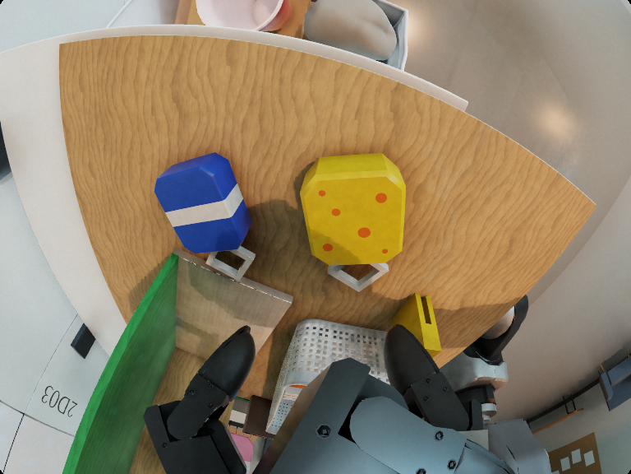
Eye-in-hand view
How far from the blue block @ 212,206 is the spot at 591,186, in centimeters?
about 153.1 cm
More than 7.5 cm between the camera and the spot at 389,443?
no
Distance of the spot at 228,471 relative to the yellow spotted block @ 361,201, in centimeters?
about 11.7 cm
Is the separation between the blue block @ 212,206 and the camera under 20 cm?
yes
